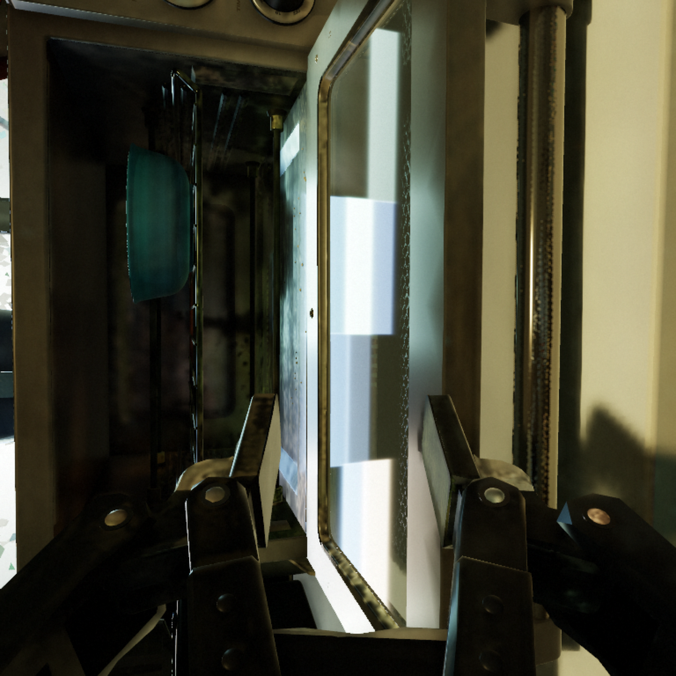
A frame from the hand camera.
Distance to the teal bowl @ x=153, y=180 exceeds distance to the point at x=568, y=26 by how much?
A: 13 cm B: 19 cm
A
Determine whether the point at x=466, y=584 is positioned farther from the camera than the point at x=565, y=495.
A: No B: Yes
A
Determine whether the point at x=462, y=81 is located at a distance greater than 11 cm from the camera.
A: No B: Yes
B
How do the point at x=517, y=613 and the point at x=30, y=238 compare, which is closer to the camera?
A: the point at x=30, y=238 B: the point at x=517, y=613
B
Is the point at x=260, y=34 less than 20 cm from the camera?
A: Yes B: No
B
